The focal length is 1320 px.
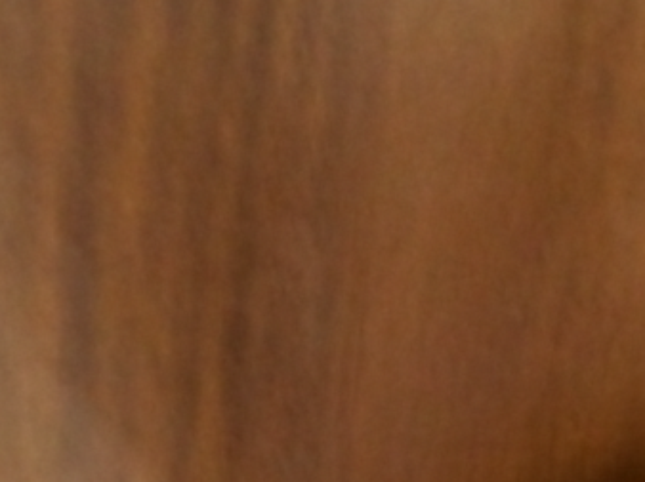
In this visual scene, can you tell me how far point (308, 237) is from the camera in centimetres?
14.4

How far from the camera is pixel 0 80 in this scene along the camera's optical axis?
0.446 feet

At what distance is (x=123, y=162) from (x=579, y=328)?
5.4cm

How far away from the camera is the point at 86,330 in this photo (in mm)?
148

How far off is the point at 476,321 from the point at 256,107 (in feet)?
0.115

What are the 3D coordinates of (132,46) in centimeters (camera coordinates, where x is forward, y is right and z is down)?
(13.5, -1.9, -2.0)

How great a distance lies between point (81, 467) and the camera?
15.6cm

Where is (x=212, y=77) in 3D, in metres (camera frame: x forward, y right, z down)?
(0.136, -0.011, -0.017)

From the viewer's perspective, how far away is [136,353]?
0.150 meters

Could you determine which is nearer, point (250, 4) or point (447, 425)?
point (250, 4)

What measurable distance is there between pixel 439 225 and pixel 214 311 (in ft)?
0.088

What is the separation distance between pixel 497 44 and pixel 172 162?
0.036 m

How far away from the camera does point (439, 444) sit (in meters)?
0.156

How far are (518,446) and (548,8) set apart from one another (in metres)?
0.053

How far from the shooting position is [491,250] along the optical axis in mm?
145

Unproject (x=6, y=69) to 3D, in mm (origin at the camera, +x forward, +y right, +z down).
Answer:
(136, -32, -17)

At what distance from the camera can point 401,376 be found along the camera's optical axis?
152mm

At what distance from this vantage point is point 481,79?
0.449 ft

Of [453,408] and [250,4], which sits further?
[453,408]
